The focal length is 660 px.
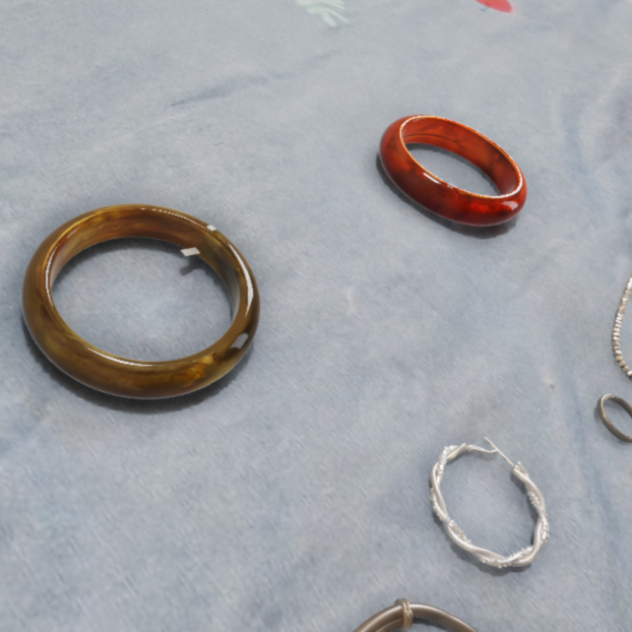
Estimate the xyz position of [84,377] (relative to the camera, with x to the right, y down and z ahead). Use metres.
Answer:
(-0.067, 0.018, 0.191)

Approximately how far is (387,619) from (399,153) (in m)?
0.200

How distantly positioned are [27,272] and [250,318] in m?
0.071

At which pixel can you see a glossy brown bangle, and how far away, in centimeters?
(102, 374), 19.0 centimeters

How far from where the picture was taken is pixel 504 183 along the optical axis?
0.338 m

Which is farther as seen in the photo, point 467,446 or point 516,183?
point 516,183

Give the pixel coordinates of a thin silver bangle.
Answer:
[401,614]

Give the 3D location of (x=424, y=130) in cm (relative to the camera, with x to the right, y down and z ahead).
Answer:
(5.7, -9.8, 34.4)

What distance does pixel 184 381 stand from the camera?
198mm

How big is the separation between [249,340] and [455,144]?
7.69 inches

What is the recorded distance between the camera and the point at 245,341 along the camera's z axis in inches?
8.40

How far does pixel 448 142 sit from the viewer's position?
0.352 metres

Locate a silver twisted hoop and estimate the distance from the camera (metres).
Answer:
[435, 479], 0.214 metres

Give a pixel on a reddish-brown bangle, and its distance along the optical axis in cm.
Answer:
[435,188], 29.9 cm

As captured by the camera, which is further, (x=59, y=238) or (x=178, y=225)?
(x=178, y=225)

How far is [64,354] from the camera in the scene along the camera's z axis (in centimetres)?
19.0

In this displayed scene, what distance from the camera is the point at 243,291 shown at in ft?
0.729

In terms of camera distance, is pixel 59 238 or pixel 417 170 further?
pixel 417 170

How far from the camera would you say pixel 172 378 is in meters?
0.196

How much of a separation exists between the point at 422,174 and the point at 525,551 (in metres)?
0.164

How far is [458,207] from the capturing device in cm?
30.0
